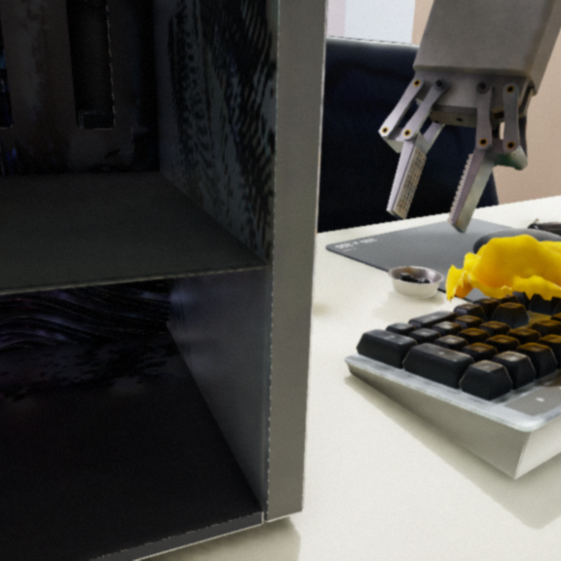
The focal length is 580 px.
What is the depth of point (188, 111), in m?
0.25
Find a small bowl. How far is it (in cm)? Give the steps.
Location: (428, 274)
Opposite edges: (391, 281), (442, 281)
Apparent size = 442 − 391 = 51 px
Real size ≈ 3.9 cm
Distance from the camera = focal length × real size / apparent size = 580 × 3.9 / 51 = 44.4 cm
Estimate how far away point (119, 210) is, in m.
0.23
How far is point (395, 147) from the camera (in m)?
0.48
